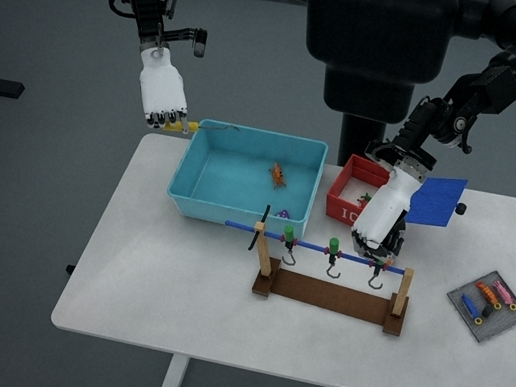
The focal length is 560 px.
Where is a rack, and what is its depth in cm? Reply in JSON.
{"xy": [285, 285], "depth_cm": 118.5}
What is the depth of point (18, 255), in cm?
203.6
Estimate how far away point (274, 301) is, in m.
1.170
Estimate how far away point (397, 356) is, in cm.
111.0
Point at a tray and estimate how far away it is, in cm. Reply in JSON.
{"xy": [498, 317], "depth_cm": 115.6}
